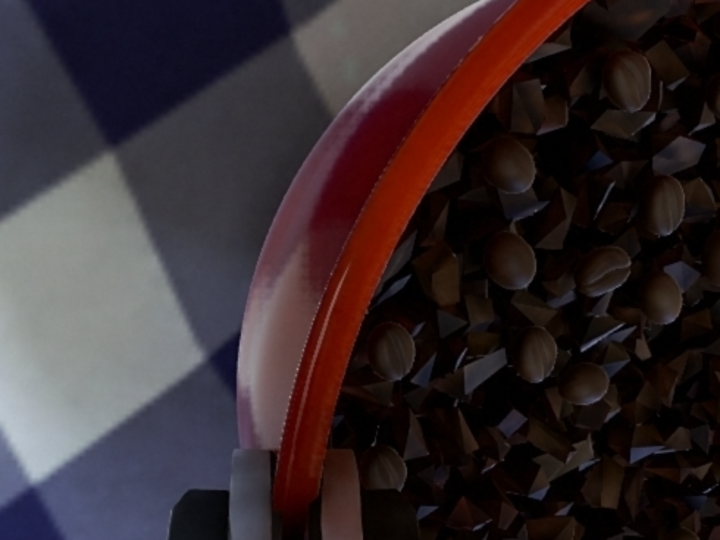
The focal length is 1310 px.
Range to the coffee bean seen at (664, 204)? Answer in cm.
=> 20.7 centimeters
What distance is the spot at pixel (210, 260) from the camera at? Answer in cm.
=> 23.2 centimeters
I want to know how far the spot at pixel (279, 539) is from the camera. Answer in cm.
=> 14.7 centimeters
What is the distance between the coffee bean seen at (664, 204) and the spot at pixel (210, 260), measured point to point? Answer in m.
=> 0.078 meters
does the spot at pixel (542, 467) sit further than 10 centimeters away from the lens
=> Yep
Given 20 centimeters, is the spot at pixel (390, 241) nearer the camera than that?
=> Yep
